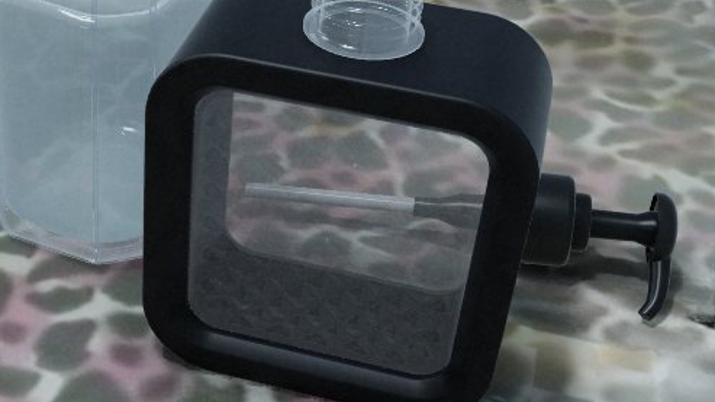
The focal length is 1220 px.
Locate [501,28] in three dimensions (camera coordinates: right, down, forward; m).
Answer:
(0.037, -0.045, 0.326)

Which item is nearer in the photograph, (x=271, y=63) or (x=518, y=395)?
(x=271, y=63)

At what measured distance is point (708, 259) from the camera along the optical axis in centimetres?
43.6

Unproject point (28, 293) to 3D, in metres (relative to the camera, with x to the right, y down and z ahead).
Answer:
(-0.104, 0.029, 0.378)

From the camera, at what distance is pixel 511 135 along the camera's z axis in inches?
11.61

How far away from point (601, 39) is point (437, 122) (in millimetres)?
289

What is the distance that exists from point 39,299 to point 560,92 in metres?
0.247

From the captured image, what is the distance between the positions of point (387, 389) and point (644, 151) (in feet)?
0.621

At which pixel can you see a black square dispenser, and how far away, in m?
(350, 267), 0.333 m

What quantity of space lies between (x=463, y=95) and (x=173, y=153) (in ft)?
0.254

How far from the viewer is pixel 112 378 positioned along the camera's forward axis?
0.352 metres

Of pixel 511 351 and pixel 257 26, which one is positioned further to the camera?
pixel 511 351

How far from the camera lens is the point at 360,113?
0.301 m

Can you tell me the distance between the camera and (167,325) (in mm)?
351

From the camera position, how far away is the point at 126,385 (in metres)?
0.350

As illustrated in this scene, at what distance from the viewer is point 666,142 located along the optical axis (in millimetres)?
497

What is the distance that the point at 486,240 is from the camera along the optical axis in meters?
0.314
